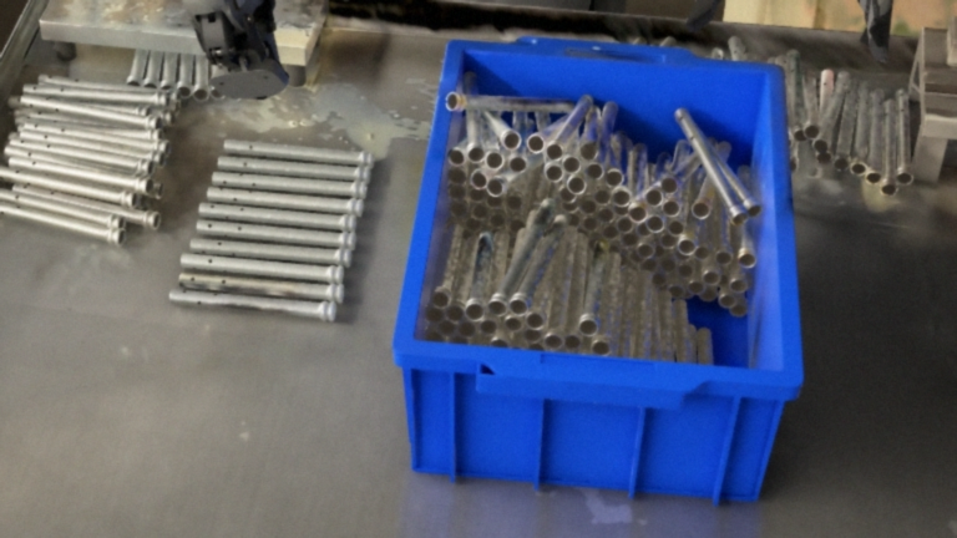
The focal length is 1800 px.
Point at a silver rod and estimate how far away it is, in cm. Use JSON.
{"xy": [234, 247], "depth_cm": 142.4}
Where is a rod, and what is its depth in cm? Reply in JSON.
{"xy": [525, 255], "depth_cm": 126.8}
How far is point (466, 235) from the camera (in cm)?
139.4
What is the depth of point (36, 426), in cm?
128.9
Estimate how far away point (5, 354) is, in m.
1.342
